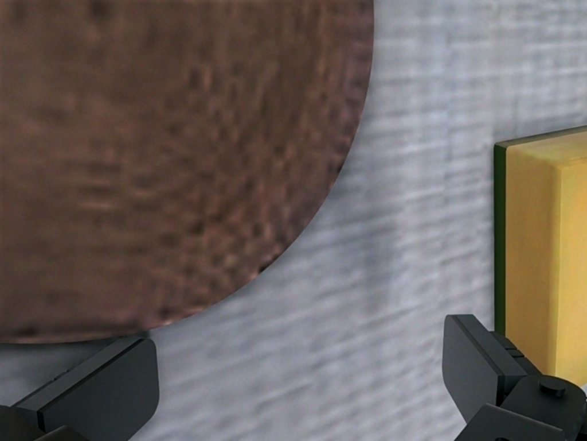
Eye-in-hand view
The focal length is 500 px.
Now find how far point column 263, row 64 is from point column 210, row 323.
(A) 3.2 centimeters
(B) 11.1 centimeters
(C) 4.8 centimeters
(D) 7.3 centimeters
D

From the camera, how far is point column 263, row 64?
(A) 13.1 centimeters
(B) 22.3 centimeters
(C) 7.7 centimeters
A

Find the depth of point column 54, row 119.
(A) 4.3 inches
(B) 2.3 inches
A

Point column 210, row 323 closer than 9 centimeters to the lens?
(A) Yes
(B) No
B

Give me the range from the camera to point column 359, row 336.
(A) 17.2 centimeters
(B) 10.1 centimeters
A

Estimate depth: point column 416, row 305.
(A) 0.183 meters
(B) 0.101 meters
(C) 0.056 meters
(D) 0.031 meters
A

